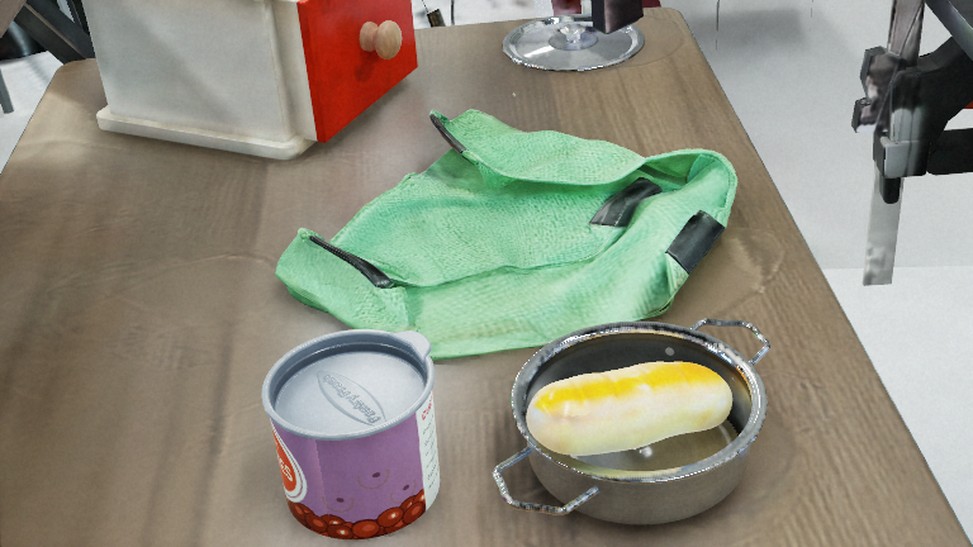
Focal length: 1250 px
Input: I'm curious how wide the bread roll is. No need to be exact.
Output: Roughly 3 cm.
Input: Can you tell whether the tin can is broader than 10 cm? Return a boolean.
Output: False
Input: What's the length of the vector from the silver pot lid near (551, 37) to the green cloth near (634, 226)? No need to be exact.
Output: Roughly 28 cm.
Input: Guess how far the silver pot lid is from the lens. No need to be exact.
Output: Roughly 87 cm.
